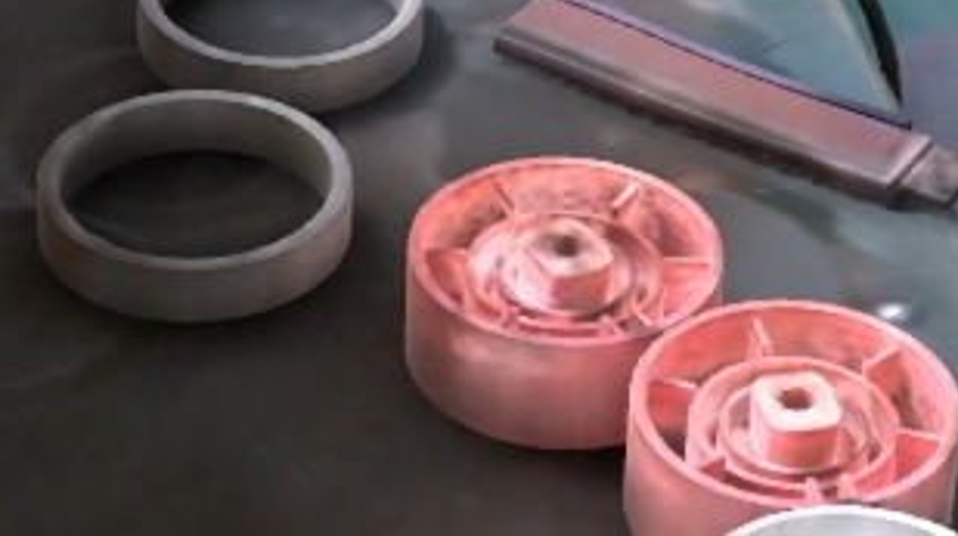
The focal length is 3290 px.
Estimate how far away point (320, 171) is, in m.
0.615
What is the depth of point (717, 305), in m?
0.571
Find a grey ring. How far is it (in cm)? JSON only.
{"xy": [274, 280], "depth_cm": 58.5}
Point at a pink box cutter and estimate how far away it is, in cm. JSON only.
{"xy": [637, 66], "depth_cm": 65.5}
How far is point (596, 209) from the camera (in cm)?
59.9
